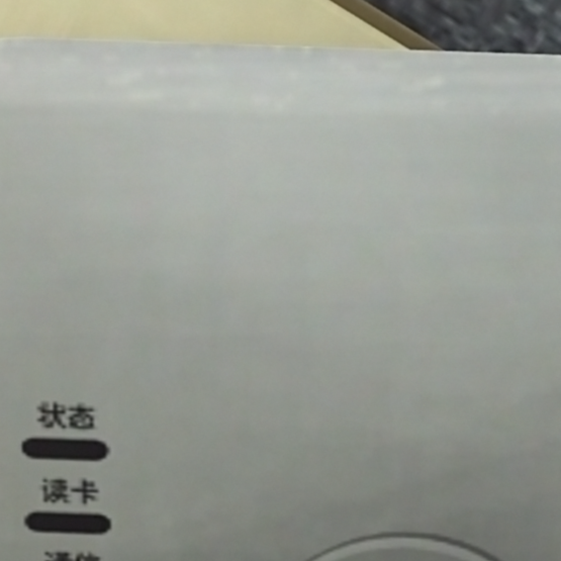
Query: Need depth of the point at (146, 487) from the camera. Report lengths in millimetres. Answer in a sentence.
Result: The image puts the point at (146, 487) at a depth of 81 mm.
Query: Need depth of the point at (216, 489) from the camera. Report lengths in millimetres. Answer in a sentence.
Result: The image puts the point at (216, 489) at a depth of 81 mm.
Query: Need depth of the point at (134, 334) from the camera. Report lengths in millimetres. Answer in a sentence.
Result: The image puts the point at (134, 334) at a depth of 79 mm.
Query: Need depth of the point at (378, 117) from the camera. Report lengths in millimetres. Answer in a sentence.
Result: The image puts the point at (378, 117) at a depth of 76 mm.
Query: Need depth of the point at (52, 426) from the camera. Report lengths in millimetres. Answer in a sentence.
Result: The image puts the point at (52, 426) at a depth of 81 mm.
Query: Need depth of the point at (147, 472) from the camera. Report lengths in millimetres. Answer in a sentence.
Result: The image puts the point at (147, 472) at a depth of 81 mm.
